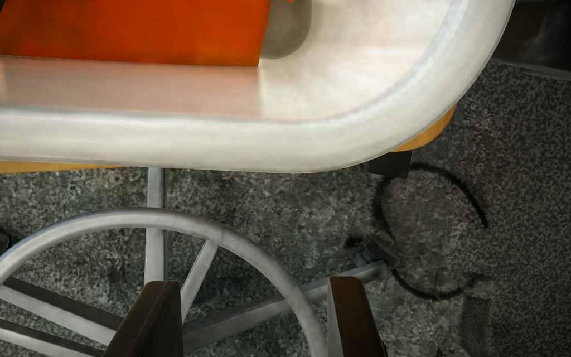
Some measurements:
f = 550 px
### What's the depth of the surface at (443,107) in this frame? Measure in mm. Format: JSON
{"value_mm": 73}

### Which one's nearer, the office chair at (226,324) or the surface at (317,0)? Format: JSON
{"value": "surface at (317,0)"}

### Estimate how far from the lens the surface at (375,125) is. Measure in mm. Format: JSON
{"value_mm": 73}

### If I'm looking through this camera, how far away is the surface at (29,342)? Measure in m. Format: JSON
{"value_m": 0.733}

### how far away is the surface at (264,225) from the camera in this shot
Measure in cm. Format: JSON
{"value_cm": 96.4}

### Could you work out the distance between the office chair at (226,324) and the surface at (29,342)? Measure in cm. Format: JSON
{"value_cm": 27.1}

